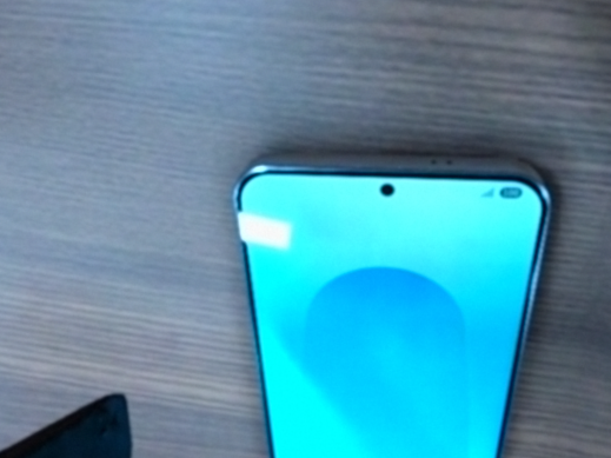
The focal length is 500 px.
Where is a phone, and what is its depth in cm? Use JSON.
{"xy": [434, 290], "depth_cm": 11.9}
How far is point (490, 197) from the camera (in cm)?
10.6
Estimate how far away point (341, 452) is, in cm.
15.0
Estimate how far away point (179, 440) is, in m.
0.17
